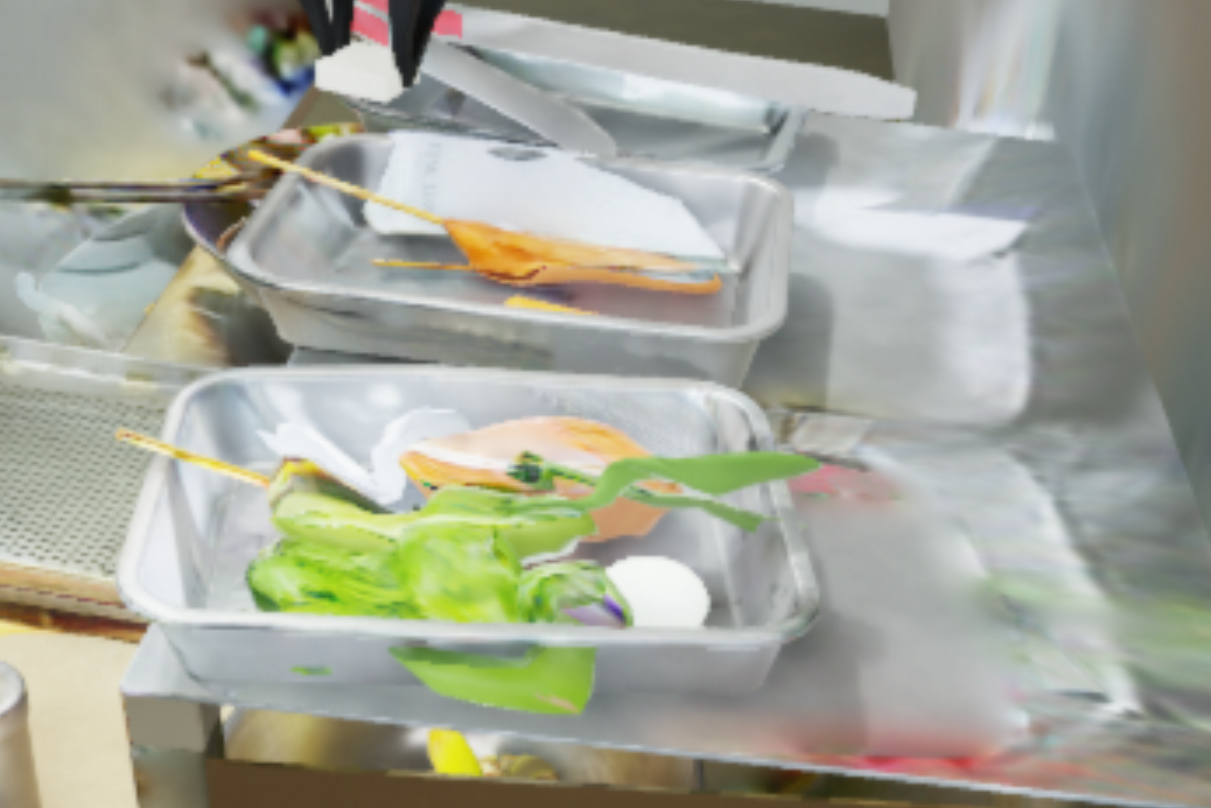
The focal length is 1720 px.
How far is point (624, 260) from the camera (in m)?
0.949
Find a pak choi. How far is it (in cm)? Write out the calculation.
Location: (306, 515)
Edge pixels: (544, 458), (544, 559)
Span in pixels = 559 - 458 = 101 px
Physical span: about 4.3 cm
Distance from the camera = focal length * physical span / span in pixels = 1720 * 4.3 / 101 = 73.2 cm
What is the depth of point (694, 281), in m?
0.945
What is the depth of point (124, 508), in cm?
133.7
